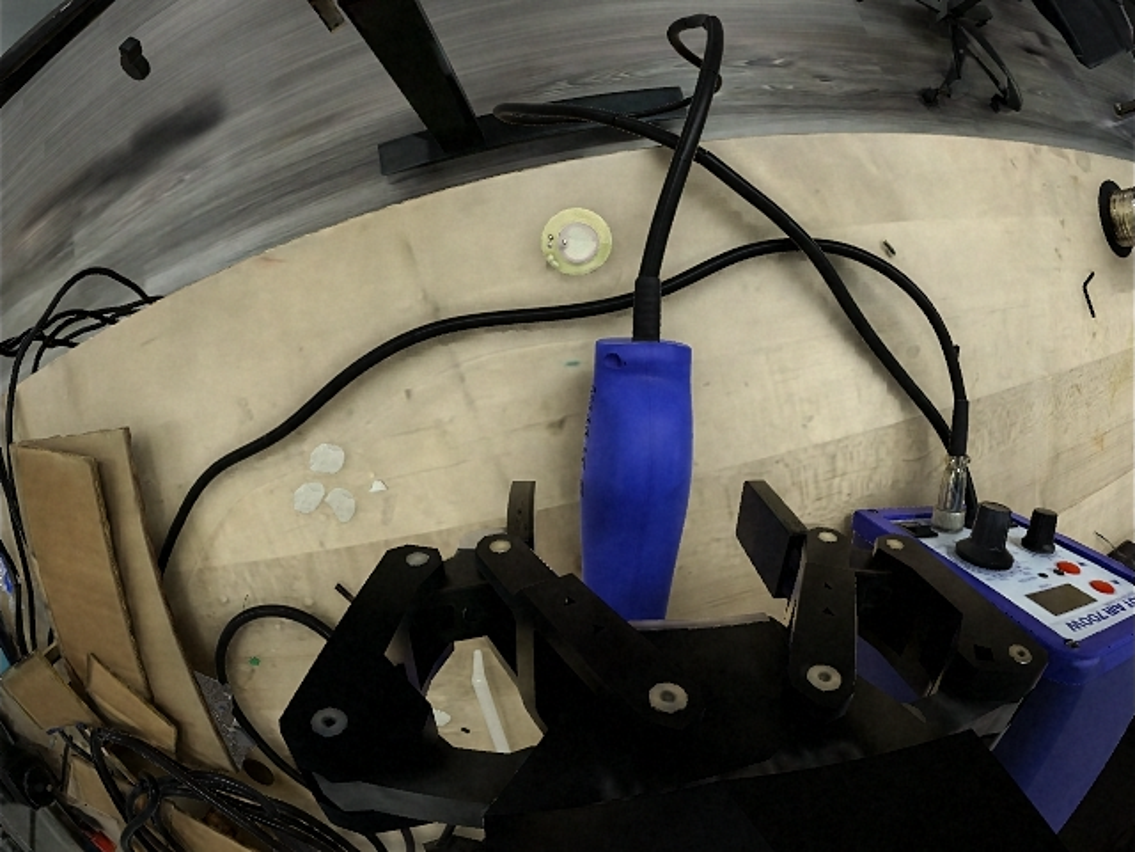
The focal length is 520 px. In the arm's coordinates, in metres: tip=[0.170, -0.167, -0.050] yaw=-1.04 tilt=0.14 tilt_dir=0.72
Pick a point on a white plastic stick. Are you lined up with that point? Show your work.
White plastic stick: at (483, 693)
Going straight down, the gripper lands at: (624, 472)
Gap right in the picture: about -0.060 m
Gap up in the picture: about -0.111 m
Picture right, in the arm's axes = (cos(yaw), sin(yaw)) = (cos(-1.04), sin(-1.04)) = (0.506, -0.862)
Picture up, in the arm's axes = (-sin(yaw), cos(yaw)) = (0.862, 0.506)
Move = gap right * picture right + gap up * picture up = -0.060 * (0.506, -0.862) + (-0.111) * (0.862, 0.506) = (-0.126, -0.004) m
New position = tip + move = (0.170, -0.167) + (-0.126, -0.004) = (0.044, -0.171) m
Distance to move = sqrt((-0.126)^2 + (-0.004)^2) = 0.126 m
Lined up (within 0.02 m)? 0.126 >= 0.02, so no
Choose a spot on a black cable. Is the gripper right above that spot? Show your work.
Black cable: at (504, 110)
Going straight down, the gripper lands at: (624, 472)
Gap right in the picture: about -0.060 m
Gap up in the picture: about 0.179 m
Picture right, in the arm's axes = (cos(yaw), sin(yaw)) = (cos(-1.04), sin(-1.04)) = (0.506, -0.862)
Picture up, in the arm's axes = (-sin(yaw), cos(yaw)) = (0.862, 0.506)
Move = gap right * picture right + gap up * picture up = -0.060 * (0.506, -0.862) + 0.179 * (0.862, 0.506) = (0.124, 0.142) m
New position = tip + move = (0.170, -0.167) + (0.124, 0.142) = (0.294, -0.025) m
Distance to move = sqrt(0.124^2 + 0.142^2) = 0.189 m
Lined up (within 0.02 m)? 0.189 >= 0.02, so no
